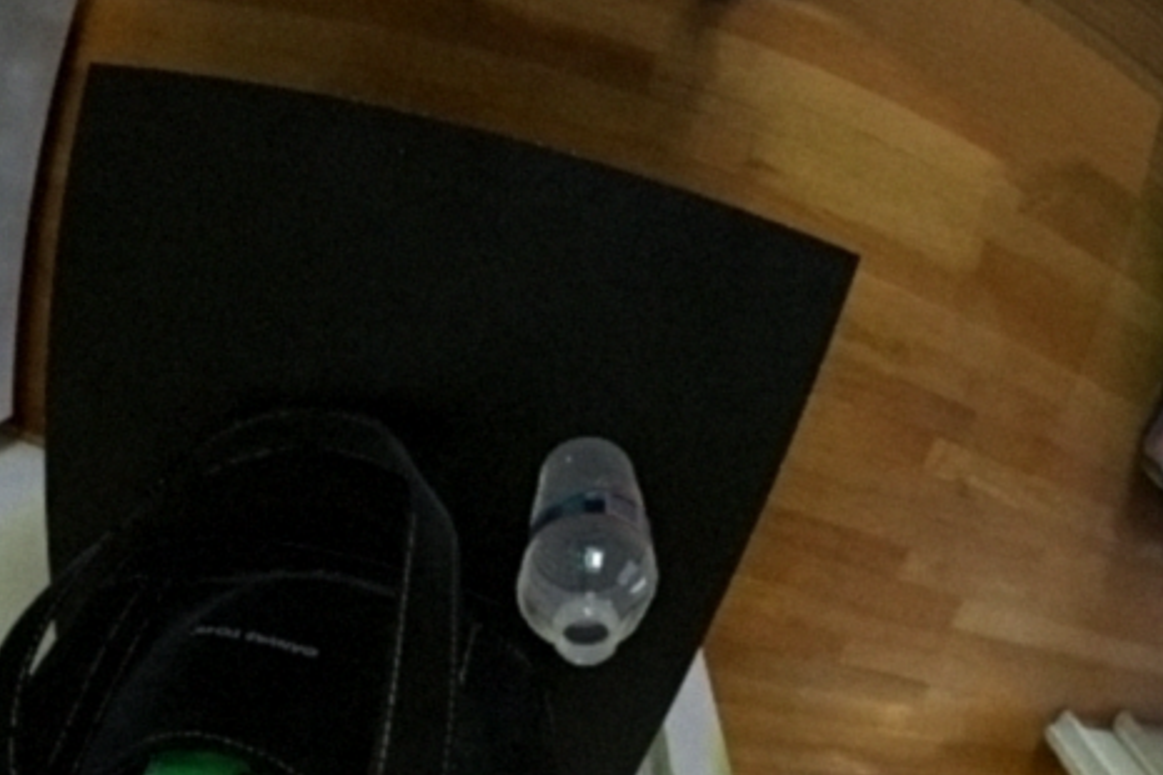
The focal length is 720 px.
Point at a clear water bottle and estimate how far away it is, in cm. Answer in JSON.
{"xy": [604, 601], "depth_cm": 30.1}
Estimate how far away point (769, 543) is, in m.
0.982
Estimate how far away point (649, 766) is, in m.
0.779
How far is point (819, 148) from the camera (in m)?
0.797
